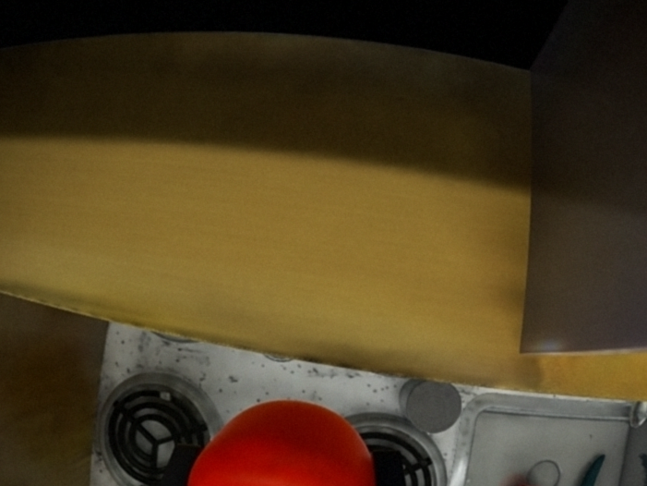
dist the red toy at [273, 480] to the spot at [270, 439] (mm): 9
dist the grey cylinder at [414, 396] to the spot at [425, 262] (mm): 195
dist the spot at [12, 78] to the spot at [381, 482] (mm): 262
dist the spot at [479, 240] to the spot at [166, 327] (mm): 119
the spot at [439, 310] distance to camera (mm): 150
